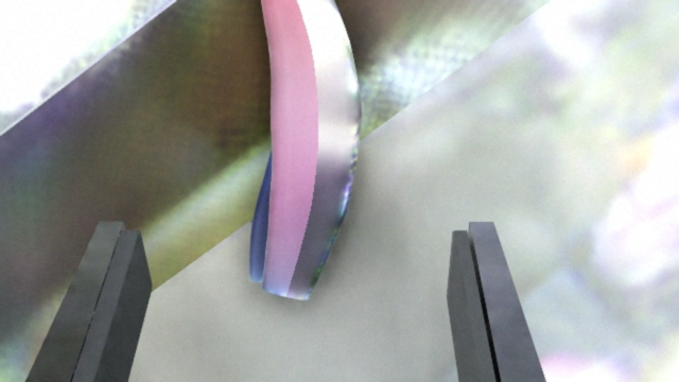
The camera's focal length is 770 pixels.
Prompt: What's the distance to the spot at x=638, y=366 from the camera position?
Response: 8.0 in

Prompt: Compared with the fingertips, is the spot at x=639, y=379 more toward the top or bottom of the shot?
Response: bottom

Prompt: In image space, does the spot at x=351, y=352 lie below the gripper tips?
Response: yes

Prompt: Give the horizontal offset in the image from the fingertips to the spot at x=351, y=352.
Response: 0.4 in right

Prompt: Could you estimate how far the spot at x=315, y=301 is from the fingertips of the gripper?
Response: 2.7 in

